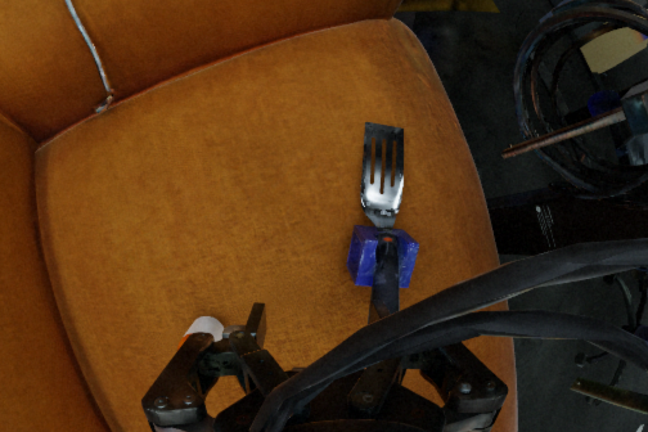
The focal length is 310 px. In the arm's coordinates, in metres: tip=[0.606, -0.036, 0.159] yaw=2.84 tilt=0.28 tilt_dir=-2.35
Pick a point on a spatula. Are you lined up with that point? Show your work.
Spatula: pixel (382, 250)
Spot straight below the gripper: (302, 289)
Offset right in the picture ≈ 0.060 m
Offset up in the picture ≈ 0.037 m
Picture right, in the arm's axes = (cos(yaw), sin(yaw)) = (cos(2.84), sin(2.84)) = (-0.955, 0.297)
Picture up, in the arm's axes = (-sin(yaw), cos(yaw)) = (-0.297, -0.955)
Move = offset right × picture right + offset up × picture up = 0.060 × (-0.955, 0.297) + 0.037 × (-0.297, -0.955) = (-0.068, -0.018) m
Target = tip + move = (0.606, -0.036) + (-0.068, -0.018) = (0.538, -0.054) m
Length of the move = √((-0.068)² + (-0.018)²) = 0.070 m
Lined up (within 0.02 m)? 0.070 ≥ 0.02, so no
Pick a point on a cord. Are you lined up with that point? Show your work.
Cord: pixel (106, 102)
Spot straight below the gripper: (302, 289)
Offset right in the picture ≈ -0.224 m
Offset up in the picture ≈ 0.192 m
Picture right, in the arm's axes = (cos(yaw), sin(yaw)) = (cos(2.84), sin(2.84)) = (-0.955, 0.297)
Picture up, in the arm's axes = (-sin(yaw), cos(yaw)) = (-0.297, -0.955)
Move = offset right × picture right + offset up × picture up = -0.224 × (-0.955, 0.297) + 0.192 × (-0.297, -0.955) = (0.157, -0.250) m
Target = tip + move = (0.606, -0.036) + (0.157, -0.250) = (0.763, -0.286) m
Length of the move = √(0.157² + (-0.250)²) = 0.295 m
Lined up (within 0.02 m)? 0.295 ≥ 0.02, so no
